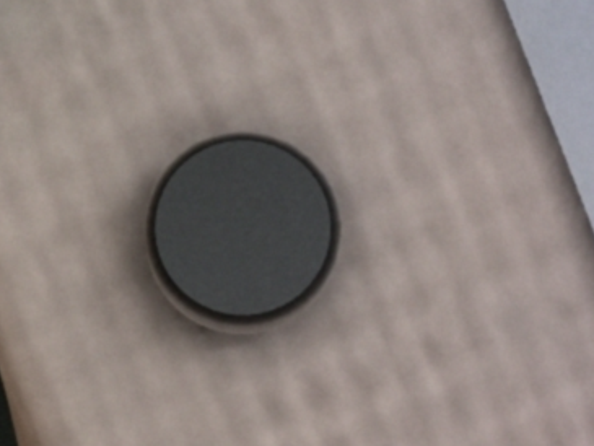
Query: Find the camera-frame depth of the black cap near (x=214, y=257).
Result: 832 mm
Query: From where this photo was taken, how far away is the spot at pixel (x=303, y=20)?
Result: 860 mm
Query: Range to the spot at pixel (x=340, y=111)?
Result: 859 mm
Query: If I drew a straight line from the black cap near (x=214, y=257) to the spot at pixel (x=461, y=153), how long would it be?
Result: 56 mm
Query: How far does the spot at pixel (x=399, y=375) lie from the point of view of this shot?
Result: 854 mm
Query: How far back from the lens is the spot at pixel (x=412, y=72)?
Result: 860 mm
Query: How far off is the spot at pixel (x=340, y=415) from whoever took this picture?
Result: 853 mm
